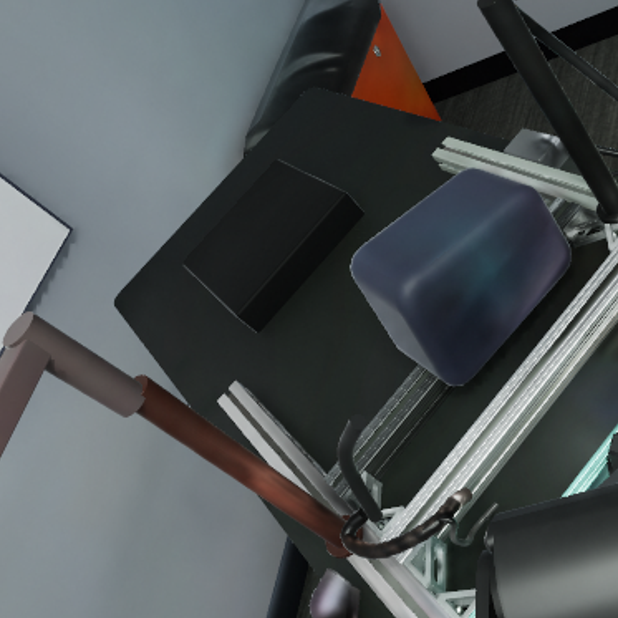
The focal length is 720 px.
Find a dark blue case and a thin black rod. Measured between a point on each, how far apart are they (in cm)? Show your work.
Dark blue case: pixel (476, 282), depth ≈ 72.4 cm
Thin black rod: pixel (577, 63), depth ≈ 73.7 cm
Gap in the image plane ≈ 24.7 cm
Depth gap = 73.7 − 72.4 = 1.3 cm
Straight-line distance = √(gap in the image plane² + depth gap²) = √(24.7² + 1.3²) = 24.7 cm
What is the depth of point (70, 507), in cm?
129.5
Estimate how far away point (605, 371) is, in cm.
73.6
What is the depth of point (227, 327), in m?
1.142
